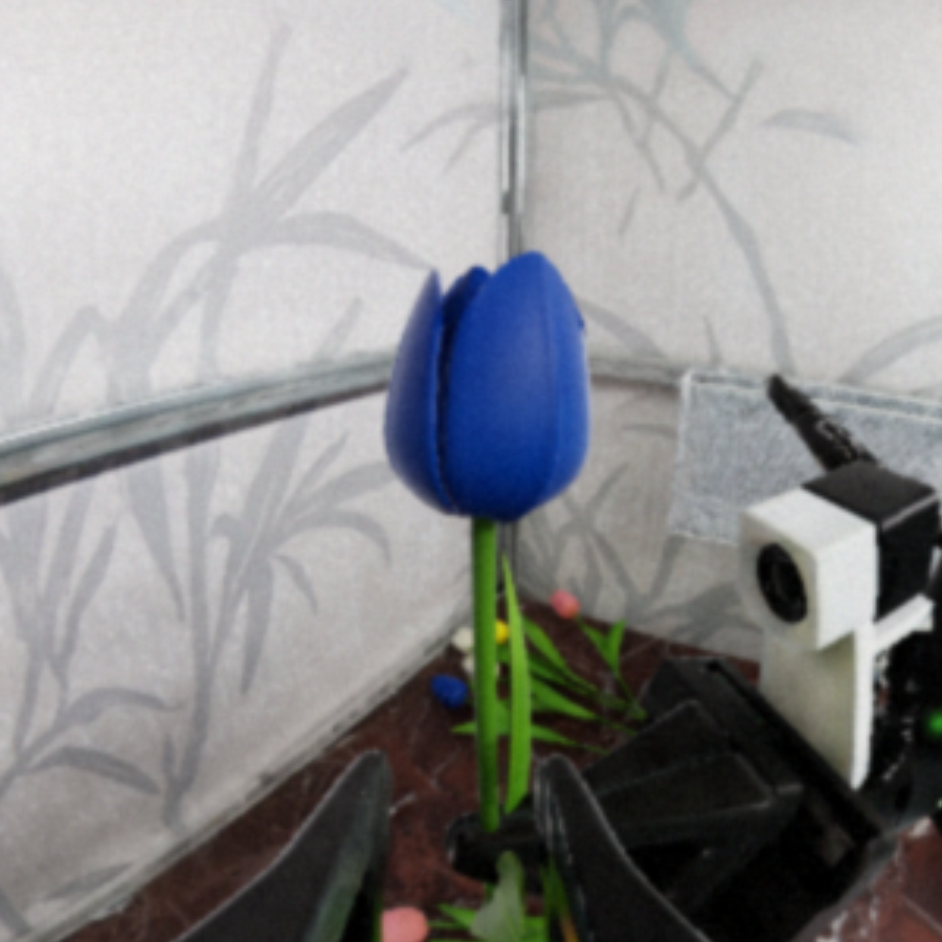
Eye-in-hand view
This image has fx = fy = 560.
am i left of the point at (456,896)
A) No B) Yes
A

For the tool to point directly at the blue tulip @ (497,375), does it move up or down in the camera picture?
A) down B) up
B

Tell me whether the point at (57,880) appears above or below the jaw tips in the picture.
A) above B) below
B

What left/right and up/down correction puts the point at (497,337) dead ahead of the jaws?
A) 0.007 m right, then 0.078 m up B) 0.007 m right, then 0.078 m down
A

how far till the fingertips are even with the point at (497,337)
0.015 m

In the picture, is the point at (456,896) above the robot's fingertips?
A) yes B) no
B

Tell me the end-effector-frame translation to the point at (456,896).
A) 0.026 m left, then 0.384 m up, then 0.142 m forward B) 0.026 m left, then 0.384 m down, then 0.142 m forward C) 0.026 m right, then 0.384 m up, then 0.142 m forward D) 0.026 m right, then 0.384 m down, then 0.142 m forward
B

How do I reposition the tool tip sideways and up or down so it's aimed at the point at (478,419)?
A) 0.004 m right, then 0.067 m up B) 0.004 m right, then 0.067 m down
A

